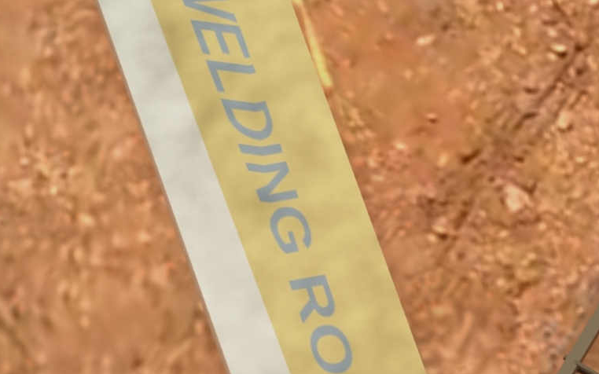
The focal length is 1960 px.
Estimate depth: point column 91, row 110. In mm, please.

826 millimetres

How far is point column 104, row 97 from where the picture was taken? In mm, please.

829 millimetres

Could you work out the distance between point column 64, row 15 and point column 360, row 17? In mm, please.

129 millimetres

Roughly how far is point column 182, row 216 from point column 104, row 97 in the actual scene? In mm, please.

95 millimetres

